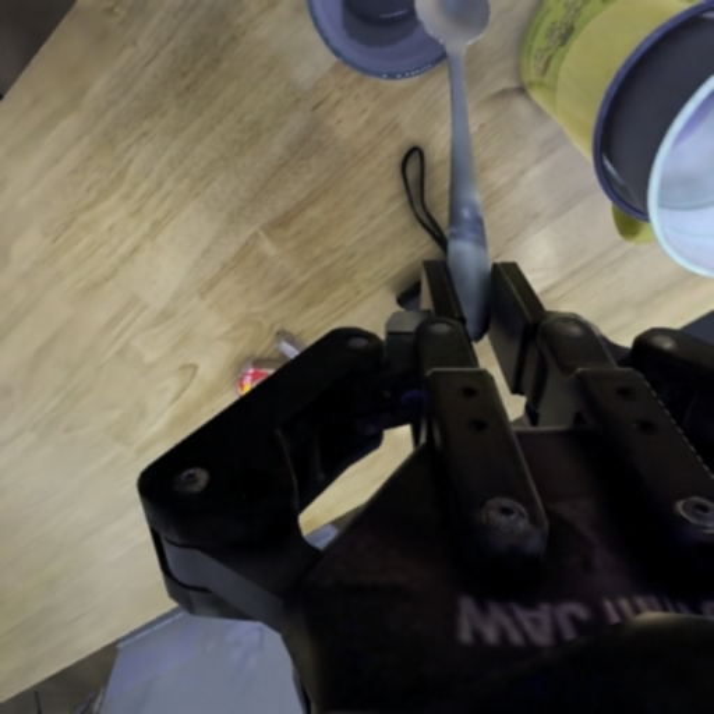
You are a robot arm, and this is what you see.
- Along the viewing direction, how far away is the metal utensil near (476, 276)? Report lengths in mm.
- 164 mm.
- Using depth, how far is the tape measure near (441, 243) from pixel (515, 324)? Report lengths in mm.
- 339 mm.
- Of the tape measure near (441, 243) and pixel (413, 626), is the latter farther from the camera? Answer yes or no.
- No.
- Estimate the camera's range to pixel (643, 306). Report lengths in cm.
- 52.3 cm.
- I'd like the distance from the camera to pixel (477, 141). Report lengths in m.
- 0.435 m.
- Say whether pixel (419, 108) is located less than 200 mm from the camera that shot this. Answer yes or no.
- No.
